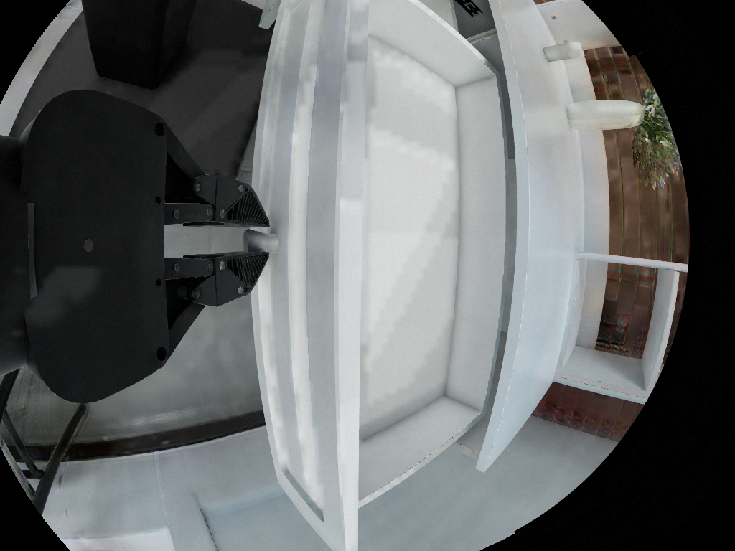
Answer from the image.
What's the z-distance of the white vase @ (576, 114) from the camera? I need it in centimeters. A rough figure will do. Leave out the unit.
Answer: 43
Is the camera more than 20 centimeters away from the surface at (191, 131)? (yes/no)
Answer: yes
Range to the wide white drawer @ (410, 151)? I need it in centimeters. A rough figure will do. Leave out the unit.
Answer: 33
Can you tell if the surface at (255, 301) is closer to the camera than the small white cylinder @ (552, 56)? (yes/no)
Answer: yes
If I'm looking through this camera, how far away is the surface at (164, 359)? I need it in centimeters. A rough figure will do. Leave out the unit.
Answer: 7
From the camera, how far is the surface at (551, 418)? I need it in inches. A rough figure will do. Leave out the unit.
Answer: 30
